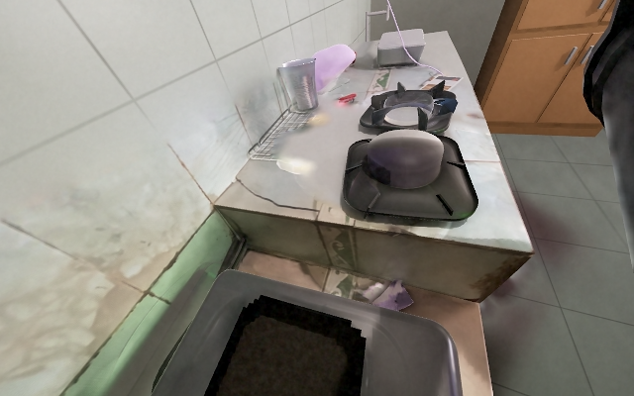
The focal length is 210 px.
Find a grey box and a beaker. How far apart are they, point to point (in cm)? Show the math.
Grey box: pixel (387, 54), depth ≈ 86.9 cm
Beaker: pixel (294, 75), depth ≈ 66.1 cm
Gap in the image plane ≈ 42.2 cm
Depth gap = 86.9 − 66.1 = 20.8 cm
Straight-line distance = √(gap in the image plane² + depth gap²) = √(42.2² + 20.8²) = 47.0 cm
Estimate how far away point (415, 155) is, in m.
0.358
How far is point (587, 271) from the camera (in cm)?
107.1
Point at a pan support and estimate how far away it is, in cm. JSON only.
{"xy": [439, 188], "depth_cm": 34.9}
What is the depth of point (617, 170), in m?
0.073
